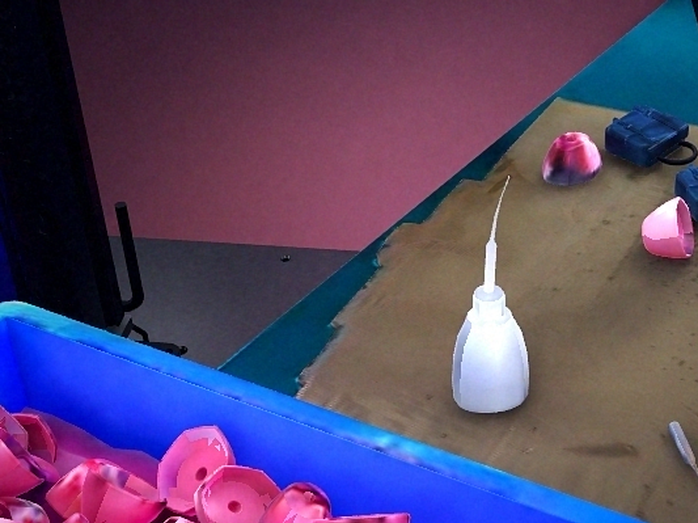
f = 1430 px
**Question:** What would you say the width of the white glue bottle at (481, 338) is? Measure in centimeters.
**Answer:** 3.3 centimetres.

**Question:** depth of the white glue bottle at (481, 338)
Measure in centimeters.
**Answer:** 65.8 centimetres.

